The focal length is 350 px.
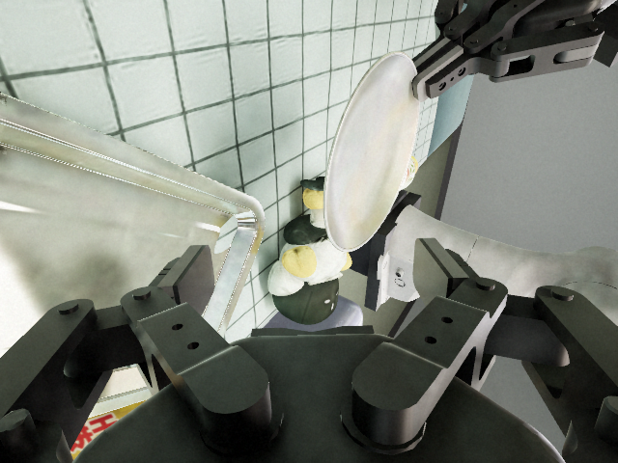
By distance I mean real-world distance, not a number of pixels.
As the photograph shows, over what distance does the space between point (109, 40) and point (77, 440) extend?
0.243m

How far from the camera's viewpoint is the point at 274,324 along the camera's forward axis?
64.1 cm

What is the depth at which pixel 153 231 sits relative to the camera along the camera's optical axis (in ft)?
0.823

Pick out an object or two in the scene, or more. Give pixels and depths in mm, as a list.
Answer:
- plush toy [306,236]: 369 mm
- round plate [375,181]: 278 mm

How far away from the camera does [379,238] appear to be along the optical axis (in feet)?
2.127

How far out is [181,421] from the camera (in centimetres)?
6.5

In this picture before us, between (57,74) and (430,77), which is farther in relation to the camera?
(430,77)

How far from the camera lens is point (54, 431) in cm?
7.1

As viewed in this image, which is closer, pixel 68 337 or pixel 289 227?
pixel 68 337

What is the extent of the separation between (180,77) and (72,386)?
0.643 feet

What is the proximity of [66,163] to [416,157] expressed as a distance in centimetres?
63.5

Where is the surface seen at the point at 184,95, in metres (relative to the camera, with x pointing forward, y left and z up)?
(0.238, 0.083, 0.092)

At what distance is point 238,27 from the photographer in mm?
254

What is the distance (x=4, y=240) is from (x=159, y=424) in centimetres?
17.4

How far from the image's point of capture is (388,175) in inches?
11.36

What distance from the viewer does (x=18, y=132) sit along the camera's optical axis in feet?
0.524

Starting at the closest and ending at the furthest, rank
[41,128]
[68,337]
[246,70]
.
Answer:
[68,337]
[41,128]
[246,70]

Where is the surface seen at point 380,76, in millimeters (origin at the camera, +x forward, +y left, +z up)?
(216, -44, 94)
